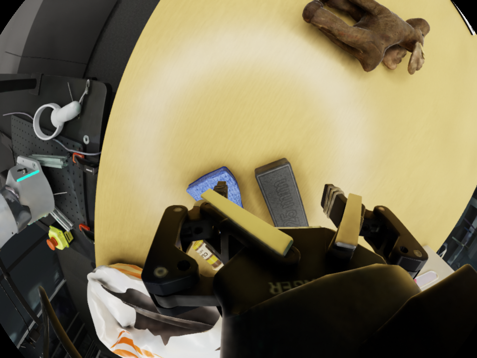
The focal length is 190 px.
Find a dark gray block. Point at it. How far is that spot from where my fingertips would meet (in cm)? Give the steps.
Where the fingertips would meet: pixel (273, 187), depth ≈ 17.1 cm
Dark gray block: pixel (281, 179), depth ≈ 24.9 cm
Ahead = object depth - fingertip depth = 24.9 - 17.1 = 7.8 cm
Right of the fingertips ≈ 2.5 cm
Down from the fingertips ≈ -0.6 cm
Total distance = √(ahead² + right² + down²) = √(7.8² + 2.5² + (-0.6)²) = 8.2 cm
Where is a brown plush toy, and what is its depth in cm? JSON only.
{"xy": [378, 29], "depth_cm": 14.2}
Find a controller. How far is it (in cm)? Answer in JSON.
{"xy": [59, 118], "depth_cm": 29.3}
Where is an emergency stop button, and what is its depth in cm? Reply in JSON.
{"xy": [59, 238], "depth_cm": 40.4}
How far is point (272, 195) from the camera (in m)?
0.26
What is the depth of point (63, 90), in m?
0.30
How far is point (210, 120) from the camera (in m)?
0.25
